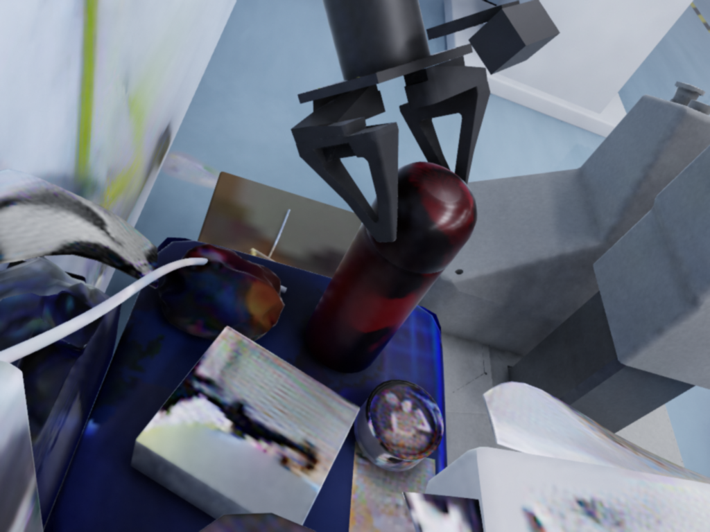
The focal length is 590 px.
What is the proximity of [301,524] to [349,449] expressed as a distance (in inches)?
3.97

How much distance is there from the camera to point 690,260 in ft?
1.954

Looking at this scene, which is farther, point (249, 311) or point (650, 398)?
point (650, 398)

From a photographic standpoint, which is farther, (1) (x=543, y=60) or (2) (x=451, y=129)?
(1) (x=543, y=60)

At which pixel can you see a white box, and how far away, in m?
[285, 433], 0.412 m

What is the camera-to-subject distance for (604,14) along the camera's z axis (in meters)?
1.838

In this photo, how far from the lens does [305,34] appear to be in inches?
72.48

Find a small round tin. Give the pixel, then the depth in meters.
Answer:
(399,424), 0.471 meters

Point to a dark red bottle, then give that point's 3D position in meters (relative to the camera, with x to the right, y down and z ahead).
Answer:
[434, 206], at (0.051, -0.039, 0.376)

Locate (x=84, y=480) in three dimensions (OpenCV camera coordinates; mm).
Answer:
(-182, 144, 393)

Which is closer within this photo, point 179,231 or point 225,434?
point 225,434

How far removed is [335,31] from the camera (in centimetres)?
35.4

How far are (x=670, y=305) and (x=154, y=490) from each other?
1.735ft

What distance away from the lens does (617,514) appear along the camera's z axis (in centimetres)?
22.0

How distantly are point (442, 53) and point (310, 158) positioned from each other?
0.105 m

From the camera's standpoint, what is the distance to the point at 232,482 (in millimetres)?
379

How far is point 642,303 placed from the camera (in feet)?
2.158

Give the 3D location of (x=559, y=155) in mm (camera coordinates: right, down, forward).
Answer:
(677, -367, 1940)

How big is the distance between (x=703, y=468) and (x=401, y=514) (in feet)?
3.787

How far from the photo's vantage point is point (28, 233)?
0.421 metres
